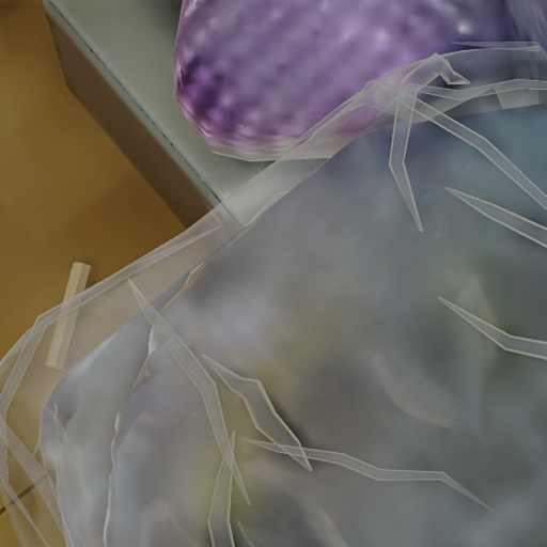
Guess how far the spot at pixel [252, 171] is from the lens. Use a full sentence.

The spot at pixel [252, 171] sits 543 mm from the camera.

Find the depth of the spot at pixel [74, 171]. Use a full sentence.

The camera sees the spot at pixel [74, 171] at a depth of 651 mm.

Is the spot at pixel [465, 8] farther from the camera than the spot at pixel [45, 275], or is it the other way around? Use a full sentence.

Between the spot at pixel [465, 8] and the spot at pixel [45, 275], the more distant from the lens is the spot at pixel [45, 275].

